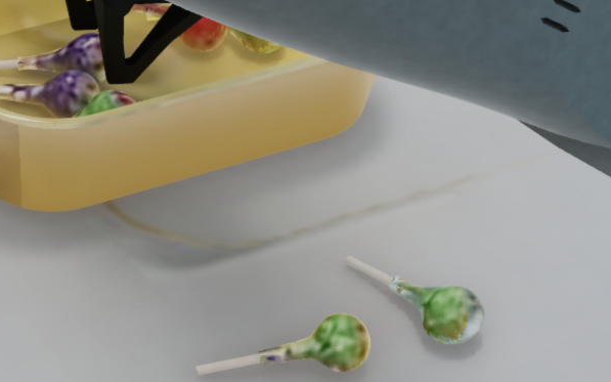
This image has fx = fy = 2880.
<question>Which is nearer to the camera, would you say: the purple lollipop at x=78, y=88 or pixel x=592, y=10?</question>
<answer>Pixel x=592, y=10</answer>
<question>Which is nearer to the camera, would you say: pixel x=366, y=13 or the green lollipop at x=460, y=315?</question>
<answer>Pixel x=366, y=13</answer>
<question>Which is nearer to the camera, would you say: pixel x=346, y=6 or pixel x=134, y=143?</question>
<answer>Pixel x=346, y=6</answer>
<question>Which is nearer to the camera, would you say: pixel x=456, y=297 or pixel x=372, y=70?</question>
<answer>Pixel x=372, y=70</answer>
<question>what depth is pixel x=400, y=80 at
I need it in cm.</question>
<answer>89 centimeters</answer>
<question>I'd like to know the distance between pixel x=366, y=13 and the purple lollipop at x=78, y=88. I need it in cm.</question>
<answer>61 centimeters</answer>
